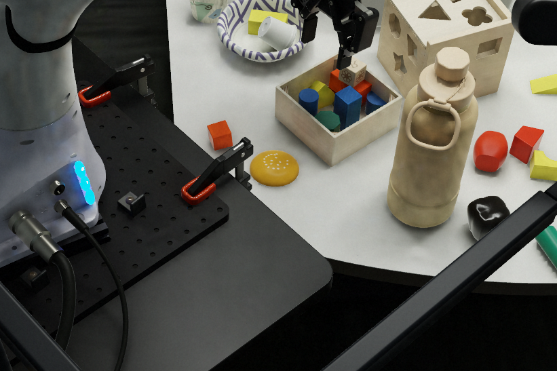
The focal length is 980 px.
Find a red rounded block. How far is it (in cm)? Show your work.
Pixel: (489, 152)
Edge pixels: (485, 170), (495, 131)
Span in the image = √((495 - 485)² + (170 - 131)²) = 40 px
True span ≈ 5.8 cm
Depth = focal length × true span / span in the image = 980 × 5.8 / 40 = 142.1 cm
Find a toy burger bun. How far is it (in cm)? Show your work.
Pixel: (266, 171)
Edge pixels: (249, 168), (299, 168)
Span in the image = 299 - 249 = 50 px
True span ≈ 7.1 cm
Depth = focal length × true span / span in the image = 980 × 7.1 / 50 = 139.2 cm
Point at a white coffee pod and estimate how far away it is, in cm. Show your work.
Pixel: (281, 30)
Edge pixels: (259, 28), (293, 40)
Span in the image = √((293 - 259)² + (40 - 28)²) = 36 px
True span ≈ 5.9 cm
Depth = focal length × true span / span in the image = 980 × 5.9 / 36 = 160.6 cm
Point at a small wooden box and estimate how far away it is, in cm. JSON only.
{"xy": [334, 144], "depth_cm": 138.2}
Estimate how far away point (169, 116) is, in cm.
250.9
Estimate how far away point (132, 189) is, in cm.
119.6
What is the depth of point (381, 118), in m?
1.418
